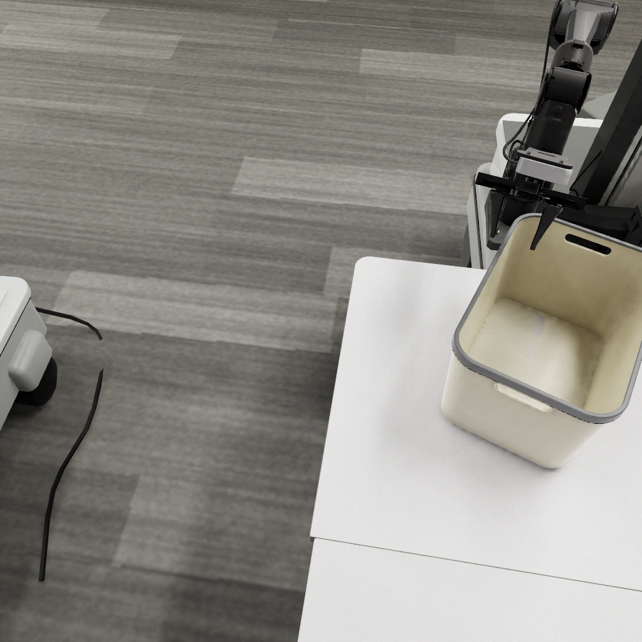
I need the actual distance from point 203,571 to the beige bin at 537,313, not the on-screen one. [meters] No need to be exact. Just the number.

1.1

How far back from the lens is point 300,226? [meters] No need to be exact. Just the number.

2.4

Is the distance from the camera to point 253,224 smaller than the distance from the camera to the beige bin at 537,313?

no

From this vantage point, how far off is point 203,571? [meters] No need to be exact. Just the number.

1.6

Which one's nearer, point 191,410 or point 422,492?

point 422,492

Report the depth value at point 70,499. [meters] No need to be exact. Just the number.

1.7

